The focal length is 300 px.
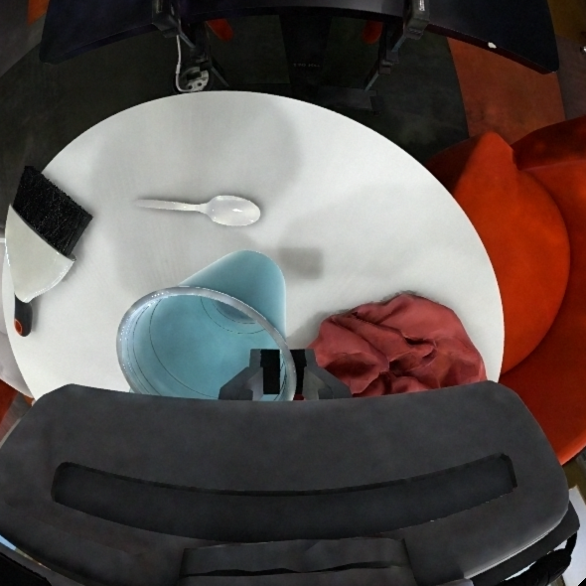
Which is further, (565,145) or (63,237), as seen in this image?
(565,145)

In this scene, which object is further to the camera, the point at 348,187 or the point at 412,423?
the point at 348,187

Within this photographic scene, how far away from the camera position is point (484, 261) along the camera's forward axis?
0.998ft

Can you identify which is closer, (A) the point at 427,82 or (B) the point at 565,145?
(B) the point at 565,145

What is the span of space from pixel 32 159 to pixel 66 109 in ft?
1.04

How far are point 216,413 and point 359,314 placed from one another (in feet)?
0.84

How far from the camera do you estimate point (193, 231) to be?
11.93 inches

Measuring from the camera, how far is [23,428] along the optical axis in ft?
0.20

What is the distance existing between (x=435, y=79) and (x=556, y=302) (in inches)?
33.44

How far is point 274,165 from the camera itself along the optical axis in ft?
0.90

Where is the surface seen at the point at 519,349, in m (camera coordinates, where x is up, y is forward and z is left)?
(-0.174, 0.717, -0.701)

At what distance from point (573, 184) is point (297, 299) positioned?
0.69 meters

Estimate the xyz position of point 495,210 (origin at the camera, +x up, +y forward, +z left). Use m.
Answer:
(0.186, 0.559, -0.472)

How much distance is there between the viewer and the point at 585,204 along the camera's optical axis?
43.7cm

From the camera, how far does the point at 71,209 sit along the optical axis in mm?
275

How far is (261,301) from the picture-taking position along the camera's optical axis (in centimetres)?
14.6

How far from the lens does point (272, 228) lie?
0.30 meters
